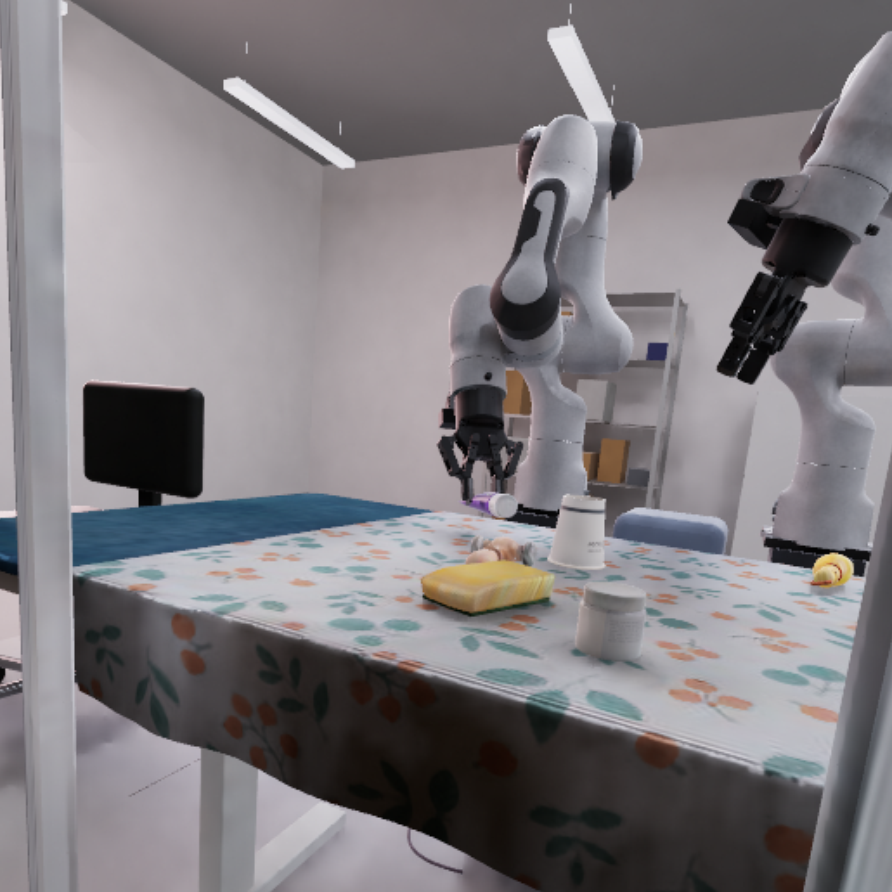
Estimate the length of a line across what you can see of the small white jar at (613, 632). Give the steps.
Physical size ≈ 4.8 cm
Opposite edges: (577, 627), (642, 637)
Size in the image = √((642 − 577)² + (637 − 627)²) = 66 px
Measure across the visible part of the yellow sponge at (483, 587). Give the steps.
Physical size ≈ 12.9 cm
Opposite edges: (422, 595), (554, 580)
Size in the image = √((554 − 422)² + (595 − 580)²) = 133 px
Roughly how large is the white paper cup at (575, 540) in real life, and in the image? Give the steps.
Physical size ≈ 9.0 cm
Opposite edges: (575, 495), (575, 568)
Size in the image = 568 − 495 = 73 px
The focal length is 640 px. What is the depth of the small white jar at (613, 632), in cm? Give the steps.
Depth = focal length × physical size ÷ size in the image = 640 × 4.8 ÷ 66 = 46.5 cm
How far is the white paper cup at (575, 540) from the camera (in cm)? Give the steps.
Depth = focal length × physical size ÷ size in the image = 640 × 9.0 ÷ 73 = 78.9 cm
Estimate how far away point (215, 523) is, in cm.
89.5
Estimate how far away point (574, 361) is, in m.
1.257
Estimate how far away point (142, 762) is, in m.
1.485
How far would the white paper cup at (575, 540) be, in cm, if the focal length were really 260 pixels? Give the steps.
Depth = focal length × physical size ÷ size in the image = 260 × 9.0 ÷ 73 = 32.1 cm
